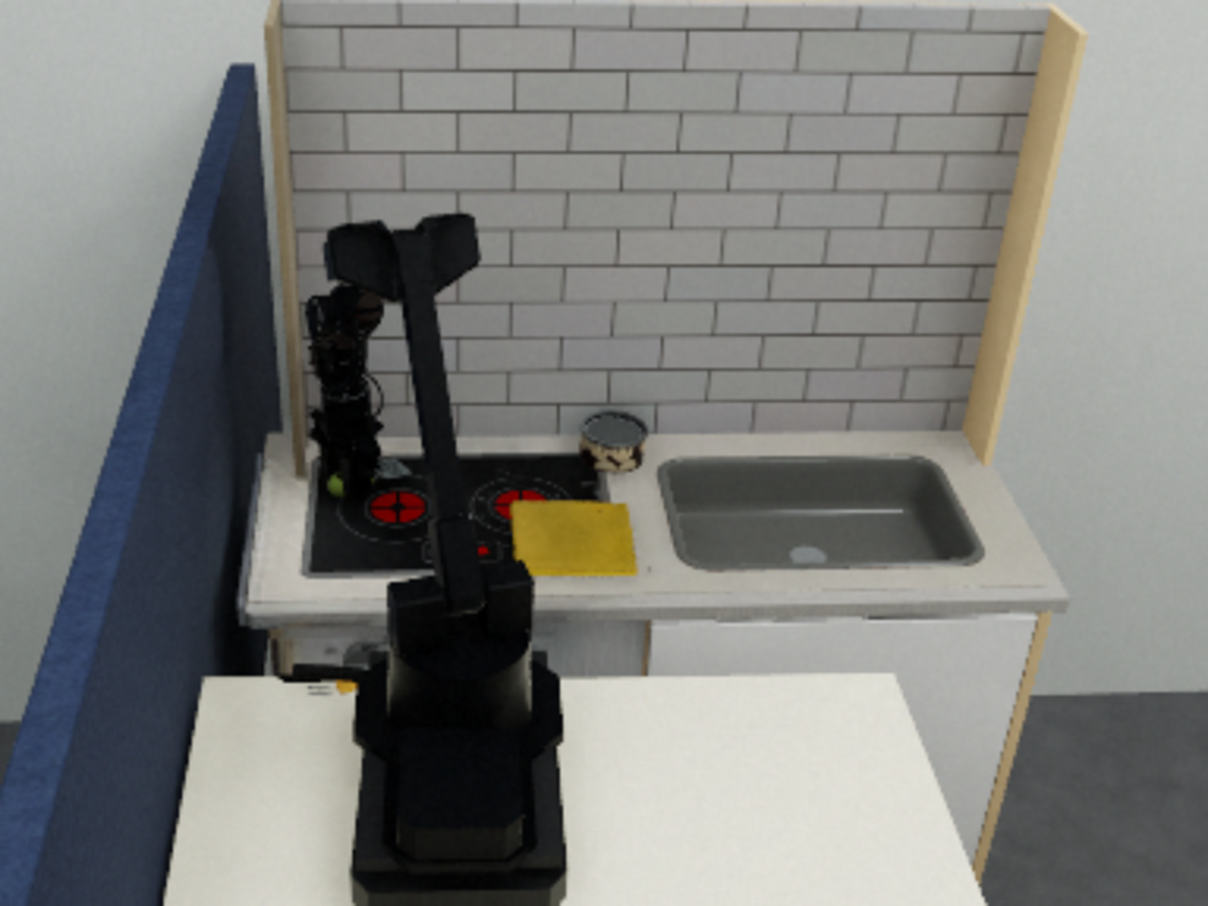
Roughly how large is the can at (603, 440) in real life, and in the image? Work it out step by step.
Physical span ≈ 6.1 cm
Opposite edges: (582, 438), (644, 445)
Apparent span = √((644 − 582)² + (445 − 438)²) = 62 px
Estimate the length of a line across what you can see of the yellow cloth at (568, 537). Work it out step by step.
Physical span ≈ 10.9 cm
Opposite edges: (513, 537), (632, 537)
Apparent span = 632 − 513 = 119 px
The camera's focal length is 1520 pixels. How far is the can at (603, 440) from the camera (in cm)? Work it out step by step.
Depth = focal length × physical span / apparent span = 1520 × 6.1 / 62 = 149.5 cm
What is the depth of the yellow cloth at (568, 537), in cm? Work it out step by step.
Depth = focal length × physical span / apparent span = 1520 × 10.9 / 119 = 139.2 cm
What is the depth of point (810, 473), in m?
1.524
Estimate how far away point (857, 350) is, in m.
1.517
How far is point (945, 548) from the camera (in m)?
1.466
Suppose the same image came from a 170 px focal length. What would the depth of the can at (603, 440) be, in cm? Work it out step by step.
Depth = focal length × physical span / apparent span = 170 × 6.1 / 62 = 16.7 cm
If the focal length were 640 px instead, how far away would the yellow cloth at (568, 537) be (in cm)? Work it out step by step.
Depth = focal length × physical span / apparent span = 640 × 10.9 / 119 = 58.6 cm
